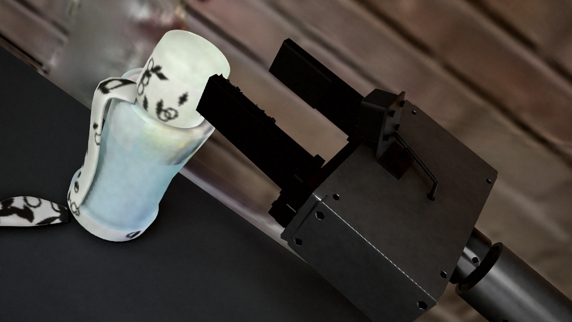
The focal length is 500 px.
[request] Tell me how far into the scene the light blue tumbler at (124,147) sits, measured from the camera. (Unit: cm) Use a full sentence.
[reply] The distance between the lens and the light blue tumbler at (124,147) is 42.1 centimeters.
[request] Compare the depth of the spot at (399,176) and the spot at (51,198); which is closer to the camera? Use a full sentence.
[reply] Out of the spot at (399,176) and the spot at (51,198), closest to the camera is the spot at (399,176).
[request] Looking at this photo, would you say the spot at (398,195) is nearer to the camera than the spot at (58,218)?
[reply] yep
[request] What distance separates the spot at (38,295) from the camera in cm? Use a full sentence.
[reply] Looking through the camera, the spot at (38,295) is about 43.2 centimeters away.
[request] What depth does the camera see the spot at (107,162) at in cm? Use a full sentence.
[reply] Along the camera's viewing axis, the spot at (107,162) is 44.3 centimeters out.
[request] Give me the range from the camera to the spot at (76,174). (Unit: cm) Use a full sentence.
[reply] The camera sees the spot at (76,174) at a depth of 49.8 centimeters.
